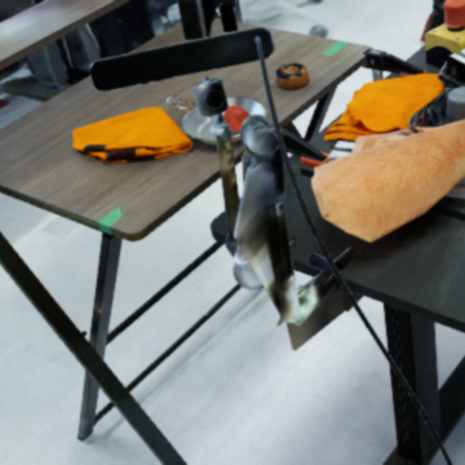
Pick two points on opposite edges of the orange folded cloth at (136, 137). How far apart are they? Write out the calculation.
Actual span ≈ 16.0 cm
Opposite edges: (80, 153), (178, 126)
Apparent span = √((178 − 80)² + (153 − 126)²) = 102 px
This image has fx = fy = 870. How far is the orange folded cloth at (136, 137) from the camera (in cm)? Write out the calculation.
Depth = focal length × actual span / apparent span = 870 × 16.0 / 102 = 136.5 cm
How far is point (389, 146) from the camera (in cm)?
108.4
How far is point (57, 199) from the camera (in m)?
1.29
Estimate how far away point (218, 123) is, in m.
0.87
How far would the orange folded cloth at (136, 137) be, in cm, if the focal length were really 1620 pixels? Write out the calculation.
Depth = focal length × actual span / apparent span = 1620 × 16.0 / 102 = 254.1 cm
